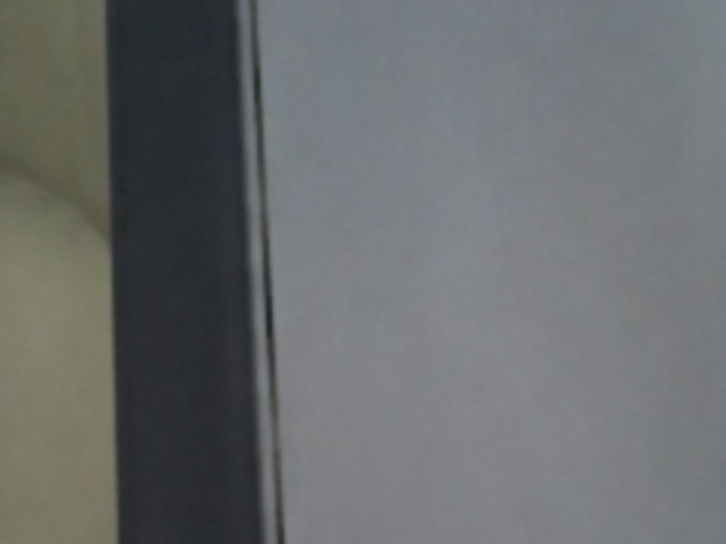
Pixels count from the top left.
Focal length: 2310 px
The distance from the camera to pixel (x=618, y=285) is thirty-four centimetres.
The z-distance from the camera to pixel (x=143, y=482) is eleven centimetres.
Pixel (x=627, y=524) has a depth from the camera of thirty-three centimetres.
Measured from the camera, pixel (x=334, y=213) is thirty-five centimetres away.
From the viewpoint of this photo, pixel (x=645, y=170) is thirty-five centimetres away.
